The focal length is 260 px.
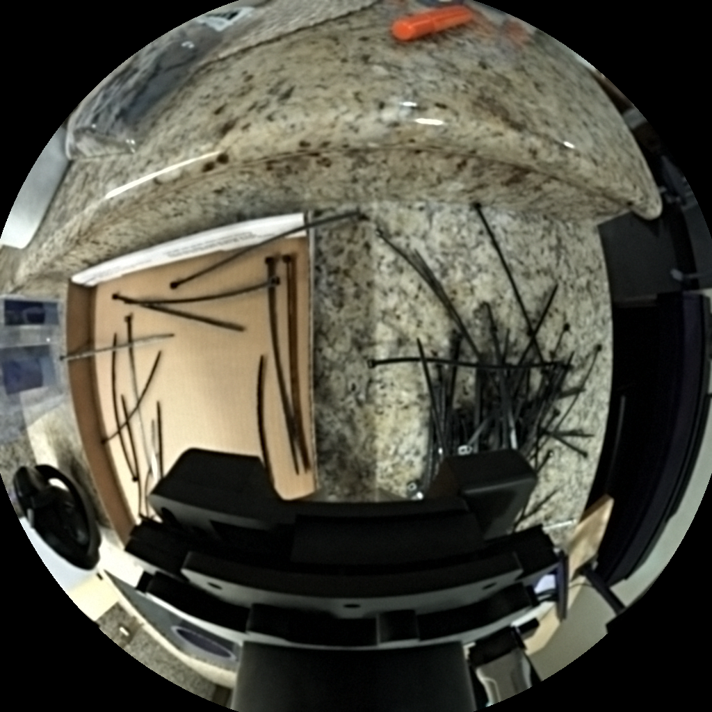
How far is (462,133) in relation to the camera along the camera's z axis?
10.0 cm

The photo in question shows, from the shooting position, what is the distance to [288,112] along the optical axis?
0.301 feet

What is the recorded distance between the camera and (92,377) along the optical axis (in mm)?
217

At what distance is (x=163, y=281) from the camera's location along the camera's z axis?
21.0cm

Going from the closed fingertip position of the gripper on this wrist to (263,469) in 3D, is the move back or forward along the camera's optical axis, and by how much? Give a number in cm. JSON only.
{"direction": "back", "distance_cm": 9.5}

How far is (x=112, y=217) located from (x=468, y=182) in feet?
0.951

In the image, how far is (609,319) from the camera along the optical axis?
0.712 ft

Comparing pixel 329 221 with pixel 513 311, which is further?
pixel 513 311

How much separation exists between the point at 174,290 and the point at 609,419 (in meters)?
1.340

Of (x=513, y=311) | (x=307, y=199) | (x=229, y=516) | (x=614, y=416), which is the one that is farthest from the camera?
(x=614, y=416)

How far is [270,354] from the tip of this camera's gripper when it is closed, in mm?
133

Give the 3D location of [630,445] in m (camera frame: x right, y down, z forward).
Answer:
(1.180, 0.384, 0.606)

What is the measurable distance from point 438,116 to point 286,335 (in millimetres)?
198

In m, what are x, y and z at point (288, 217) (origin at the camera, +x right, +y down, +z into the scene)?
(-0.051, -0.104, 0.171)

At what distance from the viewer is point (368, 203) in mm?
208

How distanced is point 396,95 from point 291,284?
6.57 inches

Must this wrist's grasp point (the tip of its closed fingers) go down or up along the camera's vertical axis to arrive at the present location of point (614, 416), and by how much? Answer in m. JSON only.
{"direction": "down", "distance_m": 0.153}

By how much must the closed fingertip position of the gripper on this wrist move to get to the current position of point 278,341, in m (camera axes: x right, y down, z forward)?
(-0.064, -0.097, 0.071)

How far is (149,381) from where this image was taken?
0.703 ft

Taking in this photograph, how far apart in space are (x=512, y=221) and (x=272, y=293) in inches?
9.84

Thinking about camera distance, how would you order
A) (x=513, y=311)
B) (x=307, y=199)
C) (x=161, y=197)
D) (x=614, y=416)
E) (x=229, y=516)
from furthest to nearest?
(x=614, y=416)
(x=513, y=311)
(x=307, y=199)
(x=161, y=197)
(x=229, y=516)

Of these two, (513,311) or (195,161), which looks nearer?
(195,161)

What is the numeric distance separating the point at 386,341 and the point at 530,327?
0.483 feet

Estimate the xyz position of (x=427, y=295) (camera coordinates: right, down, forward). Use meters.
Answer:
(0.063, -0.053, 0.215)

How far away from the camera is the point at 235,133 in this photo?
9.4 centimetres

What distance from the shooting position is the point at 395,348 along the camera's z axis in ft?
0.718

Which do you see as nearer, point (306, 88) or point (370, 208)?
point (306, 88)
